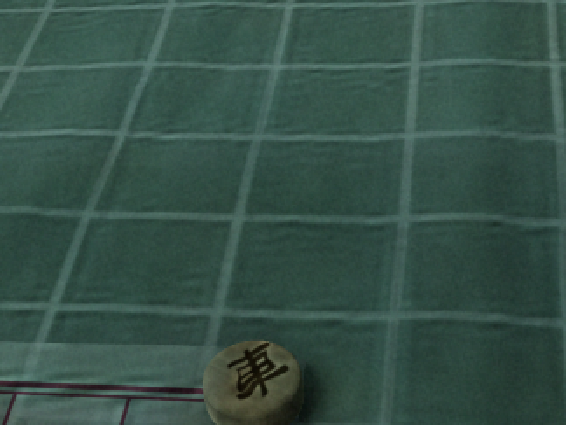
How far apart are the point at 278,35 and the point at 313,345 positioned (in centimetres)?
15.1

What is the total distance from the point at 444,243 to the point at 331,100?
7.9 centimetres

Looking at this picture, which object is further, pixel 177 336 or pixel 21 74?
pixel 21 74

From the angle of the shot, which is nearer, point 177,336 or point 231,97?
point 177,336

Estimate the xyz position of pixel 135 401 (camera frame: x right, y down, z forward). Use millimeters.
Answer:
(-38, 49, 291)

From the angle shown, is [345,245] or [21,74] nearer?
[345,245]

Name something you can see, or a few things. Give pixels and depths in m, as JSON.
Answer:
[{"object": "xiangqi chariot", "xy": [250, 376], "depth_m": 0.279}]

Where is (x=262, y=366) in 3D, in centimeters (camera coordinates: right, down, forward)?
(-0.5, 3.8, 28.1)

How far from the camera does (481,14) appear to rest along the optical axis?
413mm

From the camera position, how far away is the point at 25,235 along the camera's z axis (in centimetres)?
34.5

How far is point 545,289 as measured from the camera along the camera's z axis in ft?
1.015

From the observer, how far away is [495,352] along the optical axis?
0.294 m

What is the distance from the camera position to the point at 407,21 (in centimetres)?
41.4

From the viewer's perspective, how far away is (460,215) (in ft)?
1.097

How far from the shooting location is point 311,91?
0.387 metres

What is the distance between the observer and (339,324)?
0.306 m

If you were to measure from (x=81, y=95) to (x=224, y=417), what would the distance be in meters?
0.165

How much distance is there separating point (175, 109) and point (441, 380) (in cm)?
14.7
